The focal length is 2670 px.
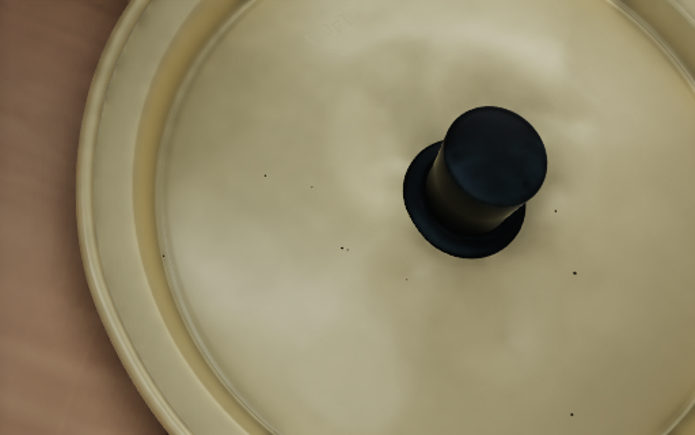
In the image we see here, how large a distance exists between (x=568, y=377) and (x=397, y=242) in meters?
0.046

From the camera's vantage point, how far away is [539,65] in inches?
23.24

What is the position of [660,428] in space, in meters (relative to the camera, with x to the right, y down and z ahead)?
(0.067, 0.045, 0.575)

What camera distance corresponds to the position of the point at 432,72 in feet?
1.915

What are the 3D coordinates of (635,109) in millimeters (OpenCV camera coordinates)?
(64, -24, 594)

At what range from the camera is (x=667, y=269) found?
58.2cm

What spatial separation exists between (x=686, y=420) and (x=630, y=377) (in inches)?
0.62

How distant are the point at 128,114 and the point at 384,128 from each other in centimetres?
5.6

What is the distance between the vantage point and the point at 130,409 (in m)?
0.554

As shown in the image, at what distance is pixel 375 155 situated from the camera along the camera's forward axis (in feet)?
1.886

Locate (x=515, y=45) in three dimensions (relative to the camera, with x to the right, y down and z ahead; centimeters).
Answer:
(3.7, -3.8, 59.1)

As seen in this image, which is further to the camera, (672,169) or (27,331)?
(672,169)

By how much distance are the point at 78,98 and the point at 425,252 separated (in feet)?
0.270

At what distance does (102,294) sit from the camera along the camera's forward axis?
55.1 centimetres

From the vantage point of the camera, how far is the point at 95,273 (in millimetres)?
552

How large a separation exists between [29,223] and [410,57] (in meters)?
0.091

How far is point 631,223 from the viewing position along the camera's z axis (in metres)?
0.582

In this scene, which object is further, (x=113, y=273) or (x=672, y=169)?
(x=672, y=169)

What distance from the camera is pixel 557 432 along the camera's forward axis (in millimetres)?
566

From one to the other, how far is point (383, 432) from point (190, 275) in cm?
5.3
